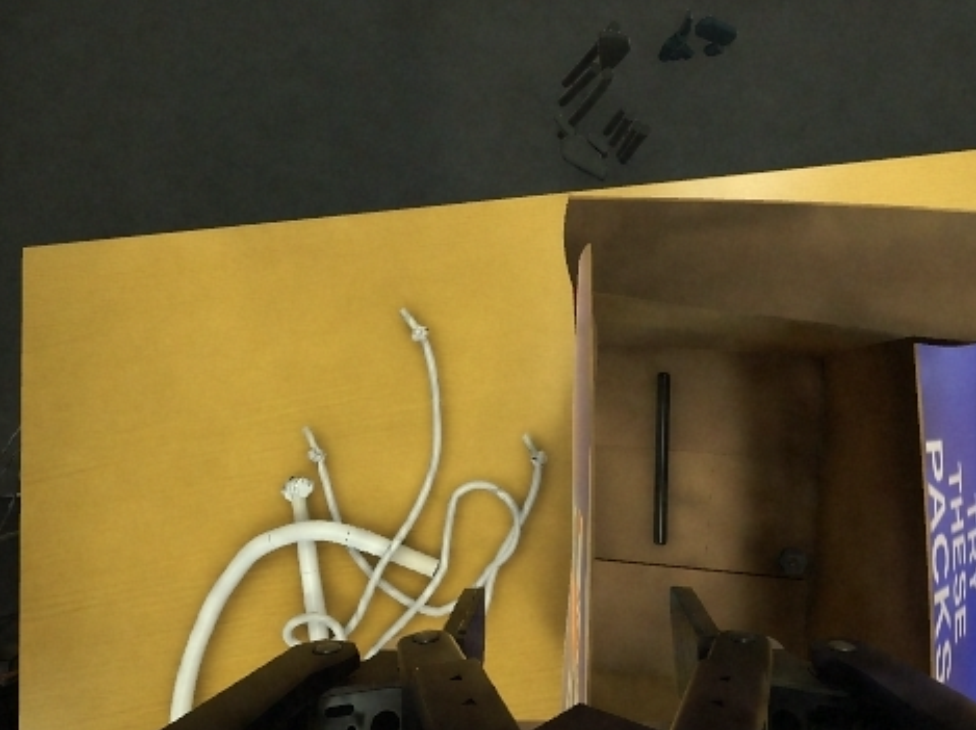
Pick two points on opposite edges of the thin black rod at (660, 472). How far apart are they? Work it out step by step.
Real size ≈ 12.2 cm
Opposite edges: (659, 544), (663, 372)
Size in the image = √((663 − 659)² + (544 − 372)²) = 172 px
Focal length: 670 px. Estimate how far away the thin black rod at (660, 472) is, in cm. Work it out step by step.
Depth = focal length × real size / size in the image = 670 × 12.2 / 172 = 47.5 cm
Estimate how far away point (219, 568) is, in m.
0.507
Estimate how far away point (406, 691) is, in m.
0.121
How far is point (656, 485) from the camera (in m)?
0.475
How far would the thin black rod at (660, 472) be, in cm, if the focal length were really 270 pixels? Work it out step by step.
Depth = focal length × real size / size in the image = 270 × 12.2 / 172 = 19.2 cm
